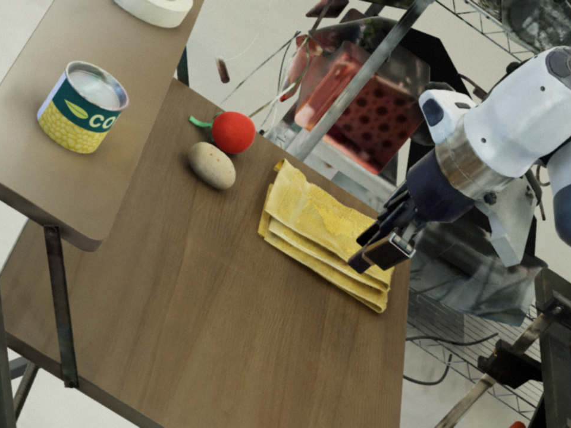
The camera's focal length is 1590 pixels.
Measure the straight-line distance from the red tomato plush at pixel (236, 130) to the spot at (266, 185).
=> About 8 centimetres
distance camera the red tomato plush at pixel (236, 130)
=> About 188 centimetres
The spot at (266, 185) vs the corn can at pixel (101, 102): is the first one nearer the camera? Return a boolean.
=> False
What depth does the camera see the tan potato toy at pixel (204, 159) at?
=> About 181 centimetres
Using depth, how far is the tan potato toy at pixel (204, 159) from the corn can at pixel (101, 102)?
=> About 38 centimetres
